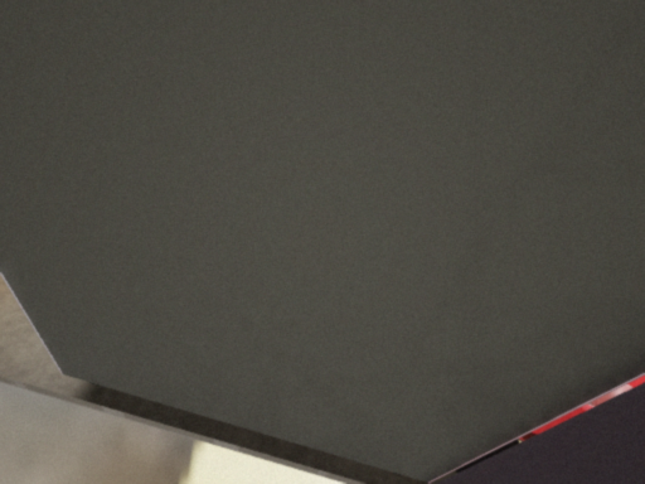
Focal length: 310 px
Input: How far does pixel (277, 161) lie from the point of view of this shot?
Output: About 14.6 in
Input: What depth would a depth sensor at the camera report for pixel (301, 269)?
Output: About 18.7 in
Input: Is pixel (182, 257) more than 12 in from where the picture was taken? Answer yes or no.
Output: Yes
